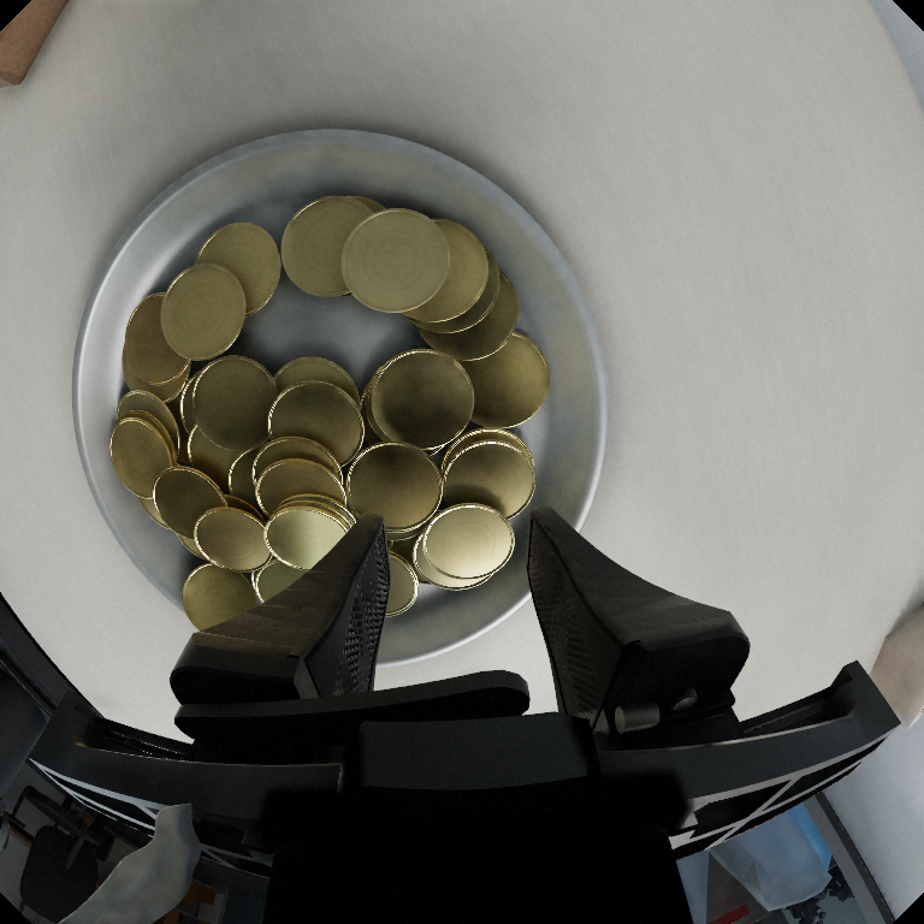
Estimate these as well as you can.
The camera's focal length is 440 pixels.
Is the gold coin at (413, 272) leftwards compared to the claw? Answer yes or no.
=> Yes.
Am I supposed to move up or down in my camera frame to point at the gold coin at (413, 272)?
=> up
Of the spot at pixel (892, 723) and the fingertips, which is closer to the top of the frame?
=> The fingertips.
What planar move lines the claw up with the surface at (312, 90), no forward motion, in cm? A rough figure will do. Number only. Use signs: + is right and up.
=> -5, 14
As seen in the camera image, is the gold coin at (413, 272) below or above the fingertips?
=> Above.
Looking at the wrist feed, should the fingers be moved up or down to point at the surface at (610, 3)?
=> up
